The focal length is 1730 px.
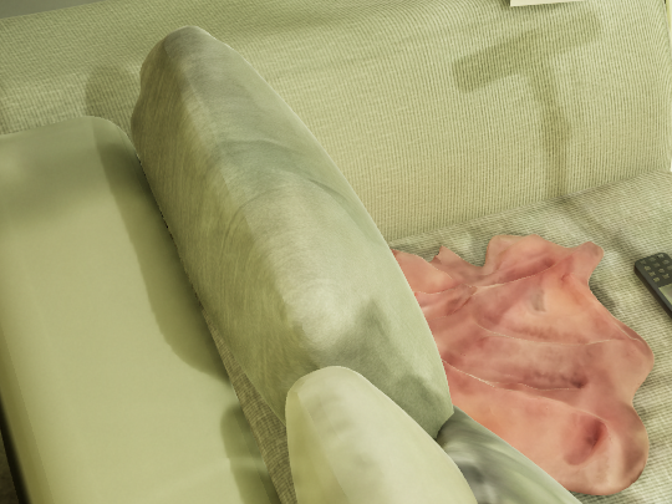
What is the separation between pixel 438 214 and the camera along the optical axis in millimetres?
2404

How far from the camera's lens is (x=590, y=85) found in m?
2.39

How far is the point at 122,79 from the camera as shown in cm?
219.4

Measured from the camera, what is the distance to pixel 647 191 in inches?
97.12

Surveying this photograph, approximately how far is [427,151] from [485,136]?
0.286 ft

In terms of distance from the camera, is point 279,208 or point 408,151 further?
point 408,151

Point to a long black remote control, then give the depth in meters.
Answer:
(671,279), 2.314 meters

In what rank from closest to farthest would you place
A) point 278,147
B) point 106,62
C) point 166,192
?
point 278,147
point 166,192
point 106,62

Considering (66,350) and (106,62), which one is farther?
(106,62)

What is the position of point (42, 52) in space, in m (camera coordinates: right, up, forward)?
(-0.377, 0.256, 2.233)

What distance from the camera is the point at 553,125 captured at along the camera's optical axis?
2.39 m

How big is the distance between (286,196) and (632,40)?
812 millimetres

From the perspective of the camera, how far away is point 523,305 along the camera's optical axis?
2.28 m

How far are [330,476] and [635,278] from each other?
866 mm

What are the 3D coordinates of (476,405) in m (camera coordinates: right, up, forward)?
(0.173, -0.189, 2.142)

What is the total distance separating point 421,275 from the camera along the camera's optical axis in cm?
230.6

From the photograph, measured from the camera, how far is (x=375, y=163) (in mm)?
2311

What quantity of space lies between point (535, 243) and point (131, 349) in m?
0.70
